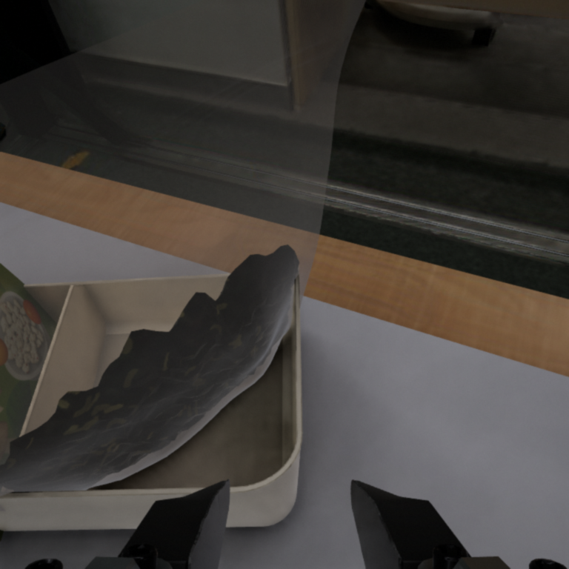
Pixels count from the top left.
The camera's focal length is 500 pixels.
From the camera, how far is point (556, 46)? 5.2 ft
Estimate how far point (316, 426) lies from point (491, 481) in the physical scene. 0.3 ft
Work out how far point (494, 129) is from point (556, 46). 1.6 ft
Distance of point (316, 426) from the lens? 1.0 ft
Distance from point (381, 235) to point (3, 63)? 3.6 ft
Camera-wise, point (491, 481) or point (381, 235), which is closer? point (491, 481)
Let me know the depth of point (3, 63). 4.4 ft
